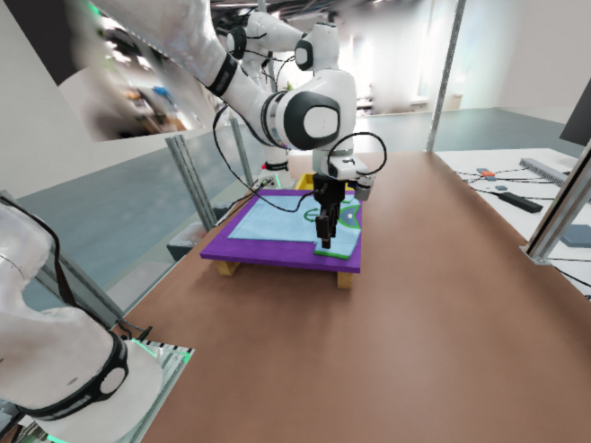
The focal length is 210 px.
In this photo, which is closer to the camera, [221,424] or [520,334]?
[221,424]

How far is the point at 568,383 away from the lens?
0.340 metres

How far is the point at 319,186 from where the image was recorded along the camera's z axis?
1.518 ft

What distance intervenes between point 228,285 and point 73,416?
374 millimetres

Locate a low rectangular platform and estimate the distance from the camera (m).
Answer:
(233, 257), 0.626 m

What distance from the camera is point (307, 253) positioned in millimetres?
589

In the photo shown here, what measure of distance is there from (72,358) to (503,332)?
0.787m

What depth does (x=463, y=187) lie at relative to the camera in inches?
39.61

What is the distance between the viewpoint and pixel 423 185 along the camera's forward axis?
1079 millimetres

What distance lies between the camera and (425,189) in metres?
1.043

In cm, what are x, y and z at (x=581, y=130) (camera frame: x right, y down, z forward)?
(147.1, -46.3, 96.6)

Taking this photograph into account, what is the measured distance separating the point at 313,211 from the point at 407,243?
14.01 inches

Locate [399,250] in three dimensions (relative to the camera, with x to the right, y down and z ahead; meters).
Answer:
(0.365, 0.100, 0.699)

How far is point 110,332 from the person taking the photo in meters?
0.407

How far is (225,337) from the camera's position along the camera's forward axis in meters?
0.535

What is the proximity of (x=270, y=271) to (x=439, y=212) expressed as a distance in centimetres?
74.0

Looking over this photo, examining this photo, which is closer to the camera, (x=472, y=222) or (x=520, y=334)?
(x=520, y=334)

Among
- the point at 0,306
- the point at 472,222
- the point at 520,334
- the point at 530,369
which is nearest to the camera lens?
the point at 0,306
